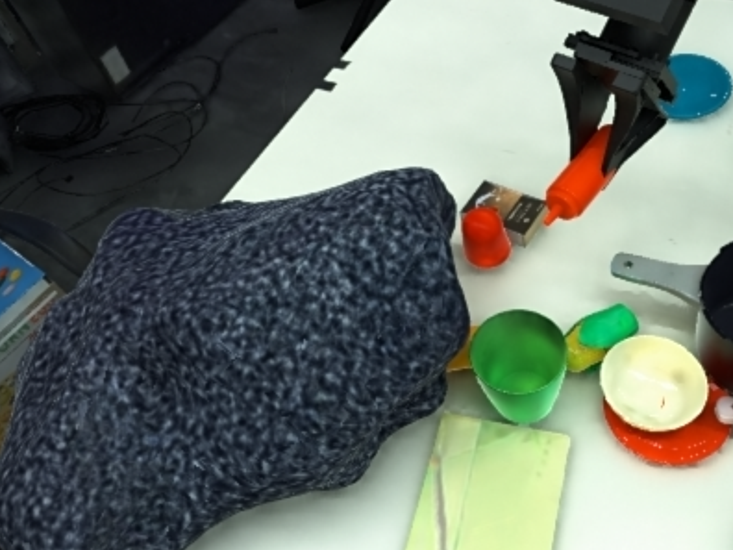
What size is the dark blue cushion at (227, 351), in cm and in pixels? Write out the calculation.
Physical size ~ 37.5 cm
Edges: (0, 452), (451, 253)
Size in the image = sqrt((451 - 0)**2 + (452 - 253)**2) = 493 px
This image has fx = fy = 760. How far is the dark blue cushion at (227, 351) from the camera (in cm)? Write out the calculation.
Distance = focal length * physical size / size in the image = 760 * 37.5 / 493 = 57.8 cm
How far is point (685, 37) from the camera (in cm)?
91.0
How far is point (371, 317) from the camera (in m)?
0.55
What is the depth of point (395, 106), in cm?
93.1
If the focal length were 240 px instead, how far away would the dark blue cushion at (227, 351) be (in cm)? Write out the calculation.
Distance = focal length * physical size / size in the image = 240 * 37.5 / 493 = 18.3 cm
